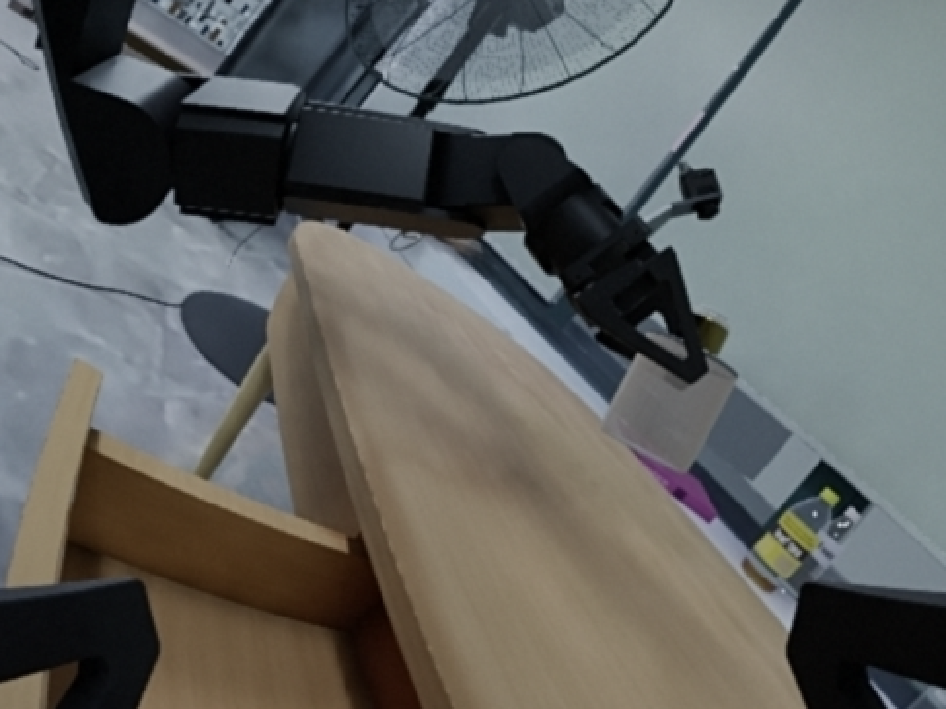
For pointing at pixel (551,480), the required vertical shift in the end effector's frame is down.
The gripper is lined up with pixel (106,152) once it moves 10.2 inches to the left and 5.5 inches up.
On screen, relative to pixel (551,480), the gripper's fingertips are lower.
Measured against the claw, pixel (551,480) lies right.
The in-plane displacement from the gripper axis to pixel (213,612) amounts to 5.3 inches to the left and 4.7 inches down.
